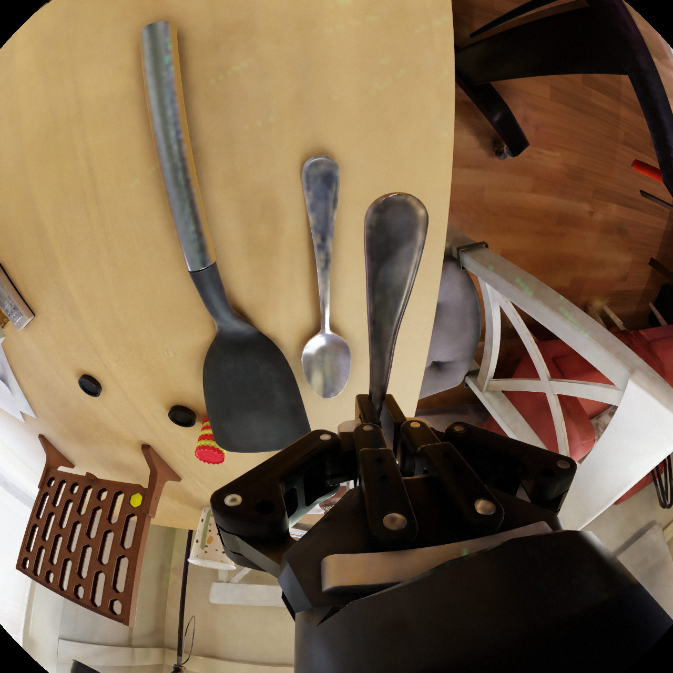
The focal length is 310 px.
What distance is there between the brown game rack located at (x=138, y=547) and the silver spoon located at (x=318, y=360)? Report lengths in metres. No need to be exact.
0.33

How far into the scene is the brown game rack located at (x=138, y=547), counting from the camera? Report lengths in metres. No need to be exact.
0.26

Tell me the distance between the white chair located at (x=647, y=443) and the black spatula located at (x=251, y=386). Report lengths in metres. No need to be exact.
0.44

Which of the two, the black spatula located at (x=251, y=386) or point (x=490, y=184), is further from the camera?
point (x=490, y=184)

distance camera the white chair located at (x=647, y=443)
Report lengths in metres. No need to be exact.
0.20

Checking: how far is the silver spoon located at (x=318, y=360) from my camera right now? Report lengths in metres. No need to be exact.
0.26

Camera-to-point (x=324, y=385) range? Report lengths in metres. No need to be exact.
0.26

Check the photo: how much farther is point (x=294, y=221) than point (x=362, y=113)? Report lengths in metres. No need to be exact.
0.04

